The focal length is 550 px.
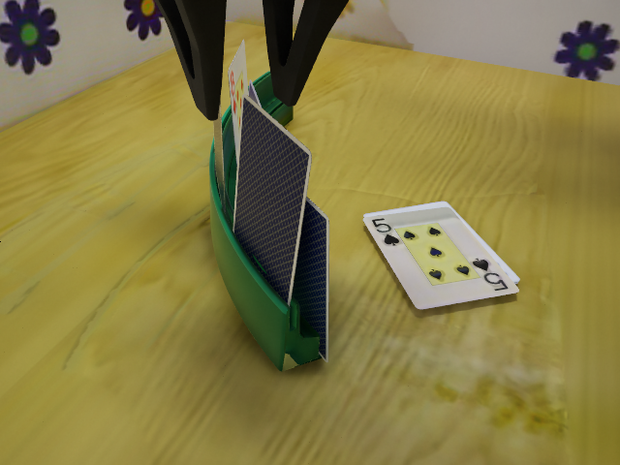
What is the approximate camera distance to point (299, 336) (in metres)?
0.26

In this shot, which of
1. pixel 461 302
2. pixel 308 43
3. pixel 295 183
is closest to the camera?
pixel 308 43

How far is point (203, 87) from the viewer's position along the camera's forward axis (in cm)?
19.1

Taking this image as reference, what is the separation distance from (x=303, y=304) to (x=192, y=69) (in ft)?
0.39

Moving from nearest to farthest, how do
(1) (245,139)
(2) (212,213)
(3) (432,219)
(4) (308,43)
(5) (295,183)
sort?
(4) (308,43)
(5) (295,183)
(1) (245,139)
(2) (212,213)
(3) (432,219)

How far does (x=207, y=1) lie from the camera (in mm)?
162

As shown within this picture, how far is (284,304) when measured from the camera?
0.787ft

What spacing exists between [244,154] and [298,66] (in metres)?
0.06

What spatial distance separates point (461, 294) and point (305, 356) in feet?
0.32

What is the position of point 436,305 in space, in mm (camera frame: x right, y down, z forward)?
(67, 39, 294)

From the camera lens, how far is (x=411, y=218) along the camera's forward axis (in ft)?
1.18

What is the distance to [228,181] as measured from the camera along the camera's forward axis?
0.36 meters

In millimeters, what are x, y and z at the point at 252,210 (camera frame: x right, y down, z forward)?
(-27, -10, 258)

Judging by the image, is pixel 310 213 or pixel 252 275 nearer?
pixel 310 213

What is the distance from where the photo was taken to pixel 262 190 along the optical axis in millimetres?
245

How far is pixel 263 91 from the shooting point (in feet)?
1.48

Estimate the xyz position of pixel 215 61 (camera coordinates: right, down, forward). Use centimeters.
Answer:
(-3.1, -5.6, 18.2)

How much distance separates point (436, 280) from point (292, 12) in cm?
16.8

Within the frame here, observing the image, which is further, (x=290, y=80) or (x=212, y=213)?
(x=212, y=213)

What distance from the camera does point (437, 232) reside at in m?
0.35

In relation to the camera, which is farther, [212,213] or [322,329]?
[212,213]

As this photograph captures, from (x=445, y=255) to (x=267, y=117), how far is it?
0.15 meters

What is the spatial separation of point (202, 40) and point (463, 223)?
23.7 centimetres
